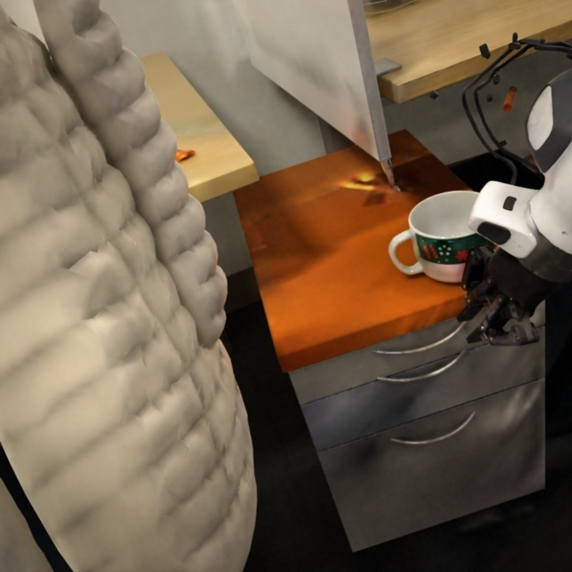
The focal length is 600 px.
How far is pixel (230, 368) from me, looking through this camera? Reply in plain English.
23.5 inches, roughly.
How much distance separates the camera from pixel (44, 63)? Reply in plain English.
Close to 15.6 inches.
What depth would a depth sensor at the camera report for pixel (366, 389)? Reply in plain English.
That's 35.0 inches.
Is pixel (395, 35) nearer to the camera than pixel (119, 90), or the other way round? Reply in plain English.
Pretty sure it's pixel (119, 90).
How far into the scene is pixel (284, 394), counting from the camera? Reply in plain English.
Its depth is about 61.1 inches.
distance camera pixel (388, 220)
Reply in plain English.
That's 39.6 inches.
Let me check the distance from pixel (395, 35) to pixel (366, 389). Reply in plain English.
About 22.8 inches apart.
